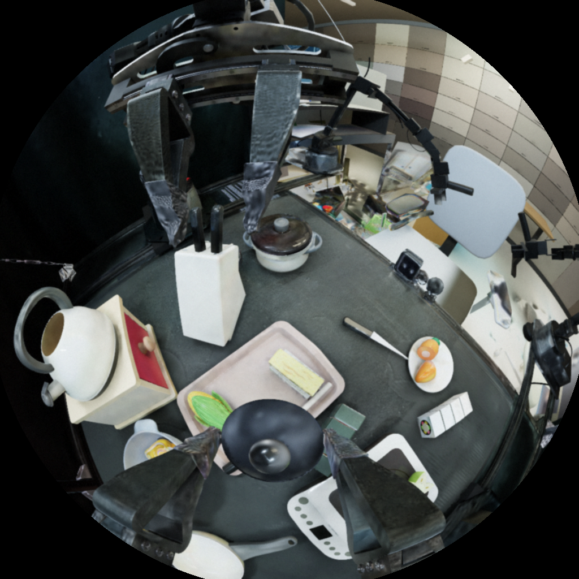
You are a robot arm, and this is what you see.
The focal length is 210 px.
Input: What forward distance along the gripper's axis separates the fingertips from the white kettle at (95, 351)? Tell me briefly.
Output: Close to 5.3 cm.
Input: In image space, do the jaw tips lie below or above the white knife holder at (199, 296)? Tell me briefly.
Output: The jaw tips appear below the white knife holder at (199, 296) in the photo.
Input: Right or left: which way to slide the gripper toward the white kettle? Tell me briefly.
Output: Left, that's it.
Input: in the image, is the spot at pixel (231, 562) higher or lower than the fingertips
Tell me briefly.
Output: The spot at pixel (231, 562) is lower in the image.
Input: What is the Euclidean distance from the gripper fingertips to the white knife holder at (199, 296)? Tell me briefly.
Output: About 21.0 cm.
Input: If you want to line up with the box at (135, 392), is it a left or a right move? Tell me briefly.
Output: Left, judging by the image.
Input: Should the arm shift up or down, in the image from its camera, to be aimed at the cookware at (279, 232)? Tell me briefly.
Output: Move the hand up.
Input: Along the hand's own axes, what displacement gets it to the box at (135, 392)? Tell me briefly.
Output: It's 18.2 cm left, 6.8 cm down and 7.6 cm forward.
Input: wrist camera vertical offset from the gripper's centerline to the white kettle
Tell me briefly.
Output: Moving 0.2 cm up aligns it.
